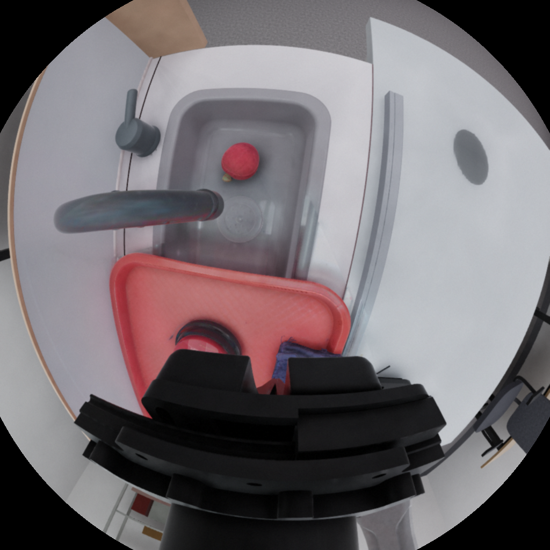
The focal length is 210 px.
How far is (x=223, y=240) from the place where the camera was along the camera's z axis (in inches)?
11.01

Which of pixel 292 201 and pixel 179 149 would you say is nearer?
pixel 179 149

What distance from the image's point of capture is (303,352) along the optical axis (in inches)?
8.92

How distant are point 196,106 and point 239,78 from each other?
0.059 metres

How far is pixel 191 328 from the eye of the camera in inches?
8.93

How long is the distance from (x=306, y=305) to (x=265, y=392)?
0.143 metres

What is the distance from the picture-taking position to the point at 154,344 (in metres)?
0.255

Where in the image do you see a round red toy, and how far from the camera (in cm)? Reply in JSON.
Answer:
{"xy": [237, 160], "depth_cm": 20.8}

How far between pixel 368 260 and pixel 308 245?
0.066m

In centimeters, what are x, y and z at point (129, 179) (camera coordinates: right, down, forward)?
(-17.9, -11.7, 20.1)

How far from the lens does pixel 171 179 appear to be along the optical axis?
20.3 centimetres

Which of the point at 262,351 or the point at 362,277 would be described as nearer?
the point at 362,277

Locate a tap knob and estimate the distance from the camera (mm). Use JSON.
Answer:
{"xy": [139, 135], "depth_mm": 153}

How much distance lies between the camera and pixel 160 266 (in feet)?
0.686

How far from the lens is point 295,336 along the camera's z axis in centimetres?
23.8

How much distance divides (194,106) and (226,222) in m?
0.157

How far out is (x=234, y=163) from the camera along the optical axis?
0.690 ft

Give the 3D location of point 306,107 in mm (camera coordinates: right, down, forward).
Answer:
(33, -174, 172)

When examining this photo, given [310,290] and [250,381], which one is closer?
[250,381]
